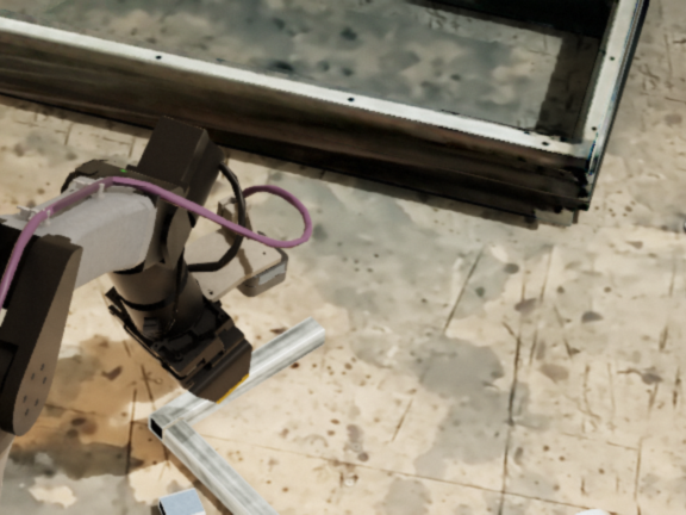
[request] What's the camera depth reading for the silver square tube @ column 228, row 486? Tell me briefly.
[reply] Maybe 212 centimetres.
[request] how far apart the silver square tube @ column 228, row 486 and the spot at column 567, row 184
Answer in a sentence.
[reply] The distance is about 42 centimetres.
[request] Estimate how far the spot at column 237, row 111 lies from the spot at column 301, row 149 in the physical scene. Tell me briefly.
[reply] Just about 7 centimetres.
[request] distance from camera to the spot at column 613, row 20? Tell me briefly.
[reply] Depth: 238 centimetres.
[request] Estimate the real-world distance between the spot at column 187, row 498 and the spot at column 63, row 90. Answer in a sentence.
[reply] That's roughly 47 centimetres.
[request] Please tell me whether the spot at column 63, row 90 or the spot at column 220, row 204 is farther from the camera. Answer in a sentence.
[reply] I'd go with the spot at column 63, row 90.
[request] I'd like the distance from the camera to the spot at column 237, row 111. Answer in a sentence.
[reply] The camera is 235 centimetres from the spot at column 237, row 111.
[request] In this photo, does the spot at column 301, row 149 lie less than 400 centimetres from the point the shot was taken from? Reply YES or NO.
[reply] YES
